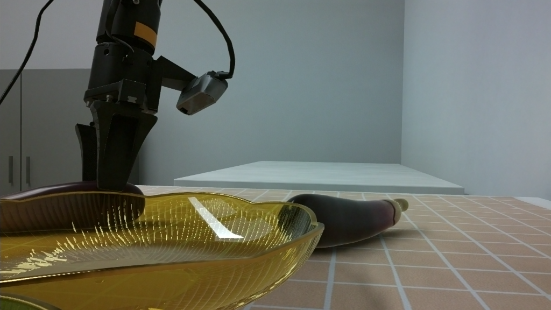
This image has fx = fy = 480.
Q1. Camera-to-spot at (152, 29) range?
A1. 47.5 cm

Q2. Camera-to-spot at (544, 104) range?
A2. 77.0 cm

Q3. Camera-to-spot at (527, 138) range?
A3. 83.7 cm

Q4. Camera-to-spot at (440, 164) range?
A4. 158.6 cm

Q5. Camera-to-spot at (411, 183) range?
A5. 127.5 cm

